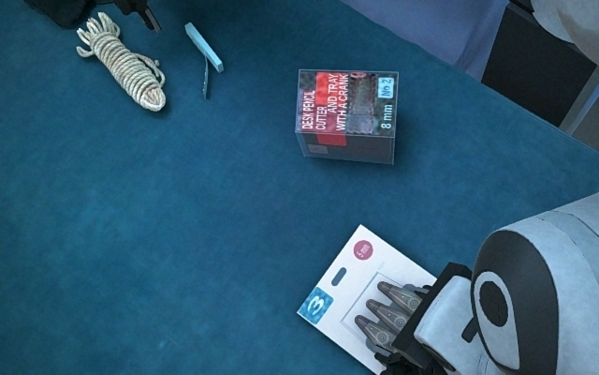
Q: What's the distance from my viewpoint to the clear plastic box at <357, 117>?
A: 794 mm.
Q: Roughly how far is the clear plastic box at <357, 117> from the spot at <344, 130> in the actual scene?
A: 21 mm.
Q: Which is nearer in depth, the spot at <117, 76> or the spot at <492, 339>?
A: The spot at <492, 339>.
